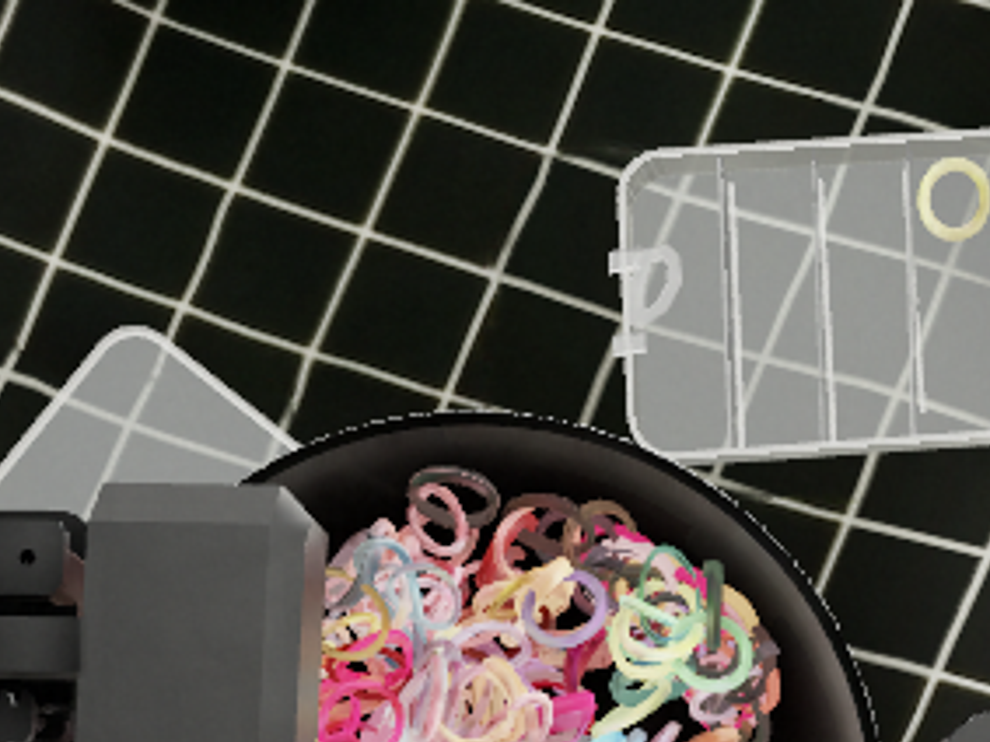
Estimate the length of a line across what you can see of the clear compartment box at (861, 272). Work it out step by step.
Real span ≈ 7.9 cm
Endpoints: (853, 136), (873, 451)
Apparent span = √((873 - 853)² + (451 - 136)²) = 316 px
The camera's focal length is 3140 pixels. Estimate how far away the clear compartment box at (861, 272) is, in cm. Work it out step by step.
Depth = focal length · real span / apparent span = 3140 · 7.9 / 316 = 78.5 cm
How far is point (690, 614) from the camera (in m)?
0.726
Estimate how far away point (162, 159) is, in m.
0.796
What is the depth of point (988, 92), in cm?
78.3
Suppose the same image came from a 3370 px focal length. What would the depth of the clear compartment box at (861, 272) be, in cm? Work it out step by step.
Depth = focal length · real span / apparent span = 3370 · 7.9 / 316 = 84.2 cm
